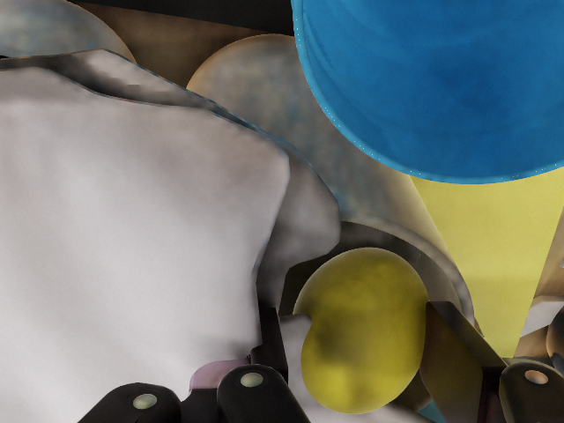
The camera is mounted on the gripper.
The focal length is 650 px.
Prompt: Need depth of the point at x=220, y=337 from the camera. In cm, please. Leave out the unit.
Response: 14

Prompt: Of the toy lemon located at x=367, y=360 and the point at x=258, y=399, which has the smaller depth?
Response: point at x=258, y=399

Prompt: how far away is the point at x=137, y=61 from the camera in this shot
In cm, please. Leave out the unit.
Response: 24

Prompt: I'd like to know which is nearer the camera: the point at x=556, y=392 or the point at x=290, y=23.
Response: point at x=556, y=392

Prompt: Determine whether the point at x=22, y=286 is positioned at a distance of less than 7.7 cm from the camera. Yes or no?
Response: No.

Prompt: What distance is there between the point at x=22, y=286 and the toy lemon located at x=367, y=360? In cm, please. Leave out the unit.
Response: 9

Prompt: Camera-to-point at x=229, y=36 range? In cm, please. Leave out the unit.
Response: 24

